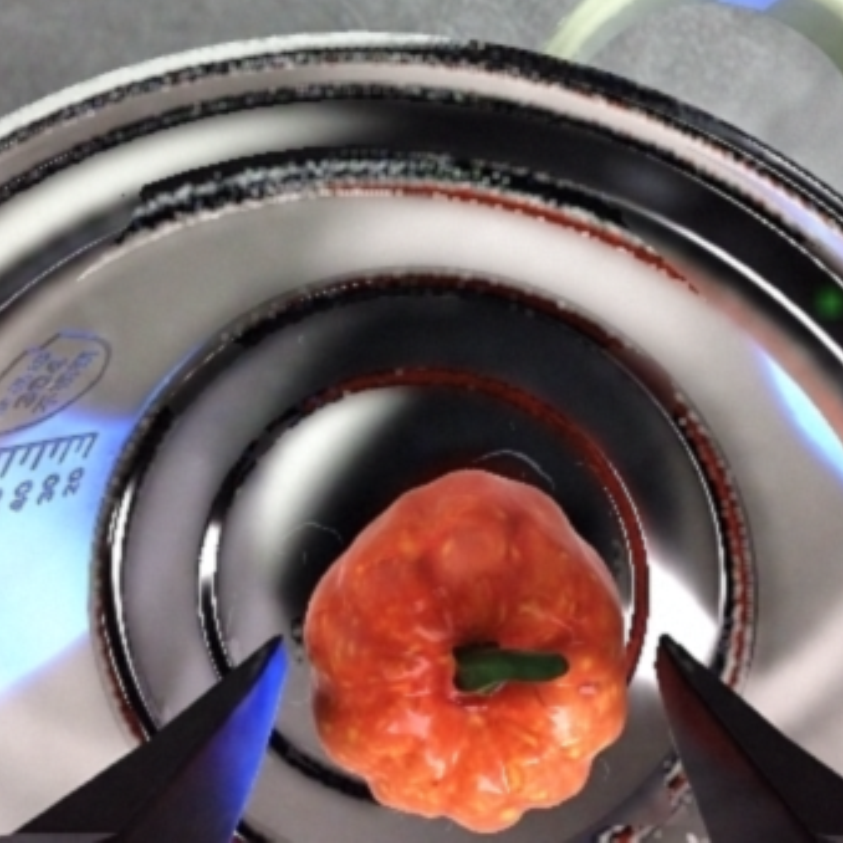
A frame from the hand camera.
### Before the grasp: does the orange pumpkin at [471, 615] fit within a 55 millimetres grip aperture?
No

